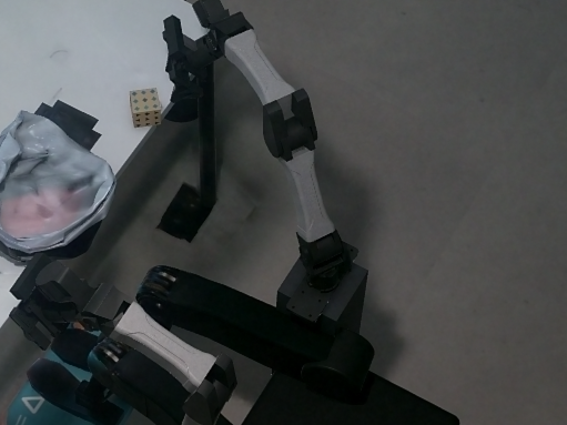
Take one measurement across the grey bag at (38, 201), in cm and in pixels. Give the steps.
Real size ~ 28.3 cm
Edges: (10, 257), (71, 138)
Apparent size = sqrt((71 - 10)**2 + (257 - 138)**2) = 134 px
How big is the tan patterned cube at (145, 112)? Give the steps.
Real size ~ 7.9 cm
Edges: (142, 90), (148, 126)
Apparent size = sqrt((148 - 142)**2 + (126 - 90)**2) = 36 px
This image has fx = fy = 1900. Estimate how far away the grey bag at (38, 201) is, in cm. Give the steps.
Distance = focal length * real size / apparent size = 1900 * 28.3 / 134 = 401.3 cm
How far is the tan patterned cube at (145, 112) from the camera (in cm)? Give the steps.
Distance = focal length * real size / apparent size = 1900 * 7.9 / 36 = 416.9 cm
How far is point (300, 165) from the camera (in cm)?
375.2
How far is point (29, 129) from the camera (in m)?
3.935
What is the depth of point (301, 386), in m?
4.051
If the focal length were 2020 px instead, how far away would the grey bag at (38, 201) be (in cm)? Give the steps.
Distance = focal length * real size / apparent size = 2020 * 28.3 / 134 = 426.6 cm
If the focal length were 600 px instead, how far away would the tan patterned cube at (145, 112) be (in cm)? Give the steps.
Distance = focal length * real size / apparent size = 600 * 7.9 / 36 = 131.7 cm
